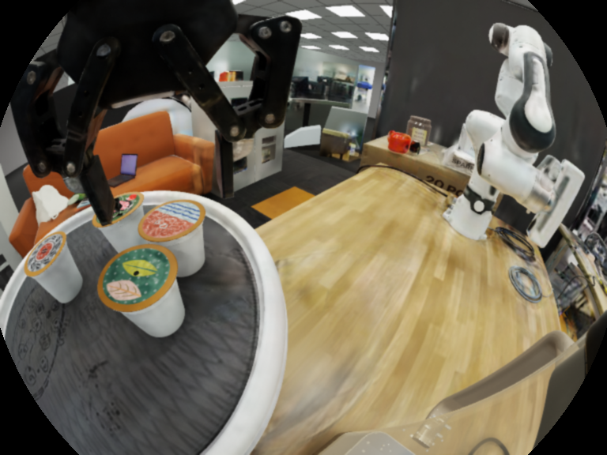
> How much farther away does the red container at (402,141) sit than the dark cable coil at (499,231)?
12.2 in
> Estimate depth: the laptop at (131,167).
52.1 in
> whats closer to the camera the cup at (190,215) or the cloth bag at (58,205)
the cup
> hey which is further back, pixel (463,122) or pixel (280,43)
pixel (463,122)
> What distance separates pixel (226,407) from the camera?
3.2 in
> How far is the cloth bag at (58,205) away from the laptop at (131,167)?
27.6 in
